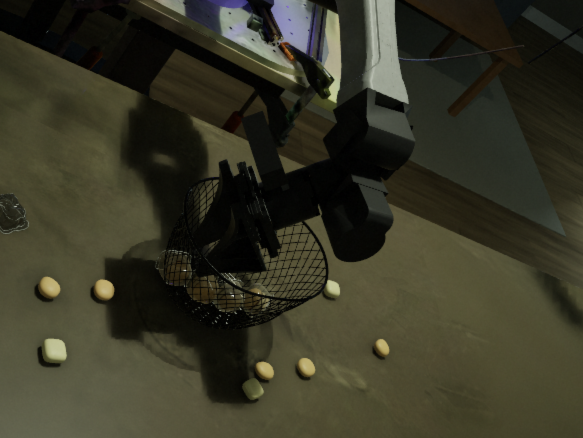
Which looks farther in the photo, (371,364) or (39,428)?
(371,364)

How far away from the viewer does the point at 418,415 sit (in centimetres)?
115.6

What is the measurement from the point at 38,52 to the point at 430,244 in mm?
688

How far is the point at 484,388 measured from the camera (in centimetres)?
128.3

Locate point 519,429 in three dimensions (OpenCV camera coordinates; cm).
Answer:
(32.3, 29.8, 127.0)

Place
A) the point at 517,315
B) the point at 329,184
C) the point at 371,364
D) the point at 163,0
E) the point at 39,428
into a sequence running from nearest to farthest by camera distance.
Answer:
the point at 39,428, the point at 329,184, the point at 371,364, the point at 163,0, the point at 517,315

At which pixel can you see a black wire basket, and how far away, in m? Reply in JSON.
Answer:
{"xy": [311, 232], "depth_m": 1.080}

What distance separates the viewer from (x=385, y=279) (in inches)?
51.57

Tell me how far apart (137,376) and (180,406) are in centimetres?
5.6

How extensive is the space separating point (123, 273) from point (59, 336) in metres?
0.130

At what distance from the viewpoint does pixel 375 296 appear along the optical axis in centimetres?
126.7

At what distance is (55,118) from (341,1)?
1.268 ft

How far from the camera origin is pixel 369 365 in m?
1.161

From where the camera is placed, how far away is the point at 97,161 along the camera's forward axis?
1.096 m

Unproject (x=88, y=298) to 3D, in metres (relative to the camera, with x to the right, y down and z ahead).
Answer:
(-0.219, 0.086, 0.948)

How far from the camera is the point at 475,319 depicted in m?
1.387

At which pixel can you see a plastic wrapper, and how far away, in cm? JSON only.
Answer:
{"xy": [10, 218], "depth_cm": 93.3}

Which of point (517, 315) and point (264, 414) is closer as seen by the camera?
point (264, 414)

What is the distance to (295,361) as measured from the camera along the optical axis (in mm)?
1081
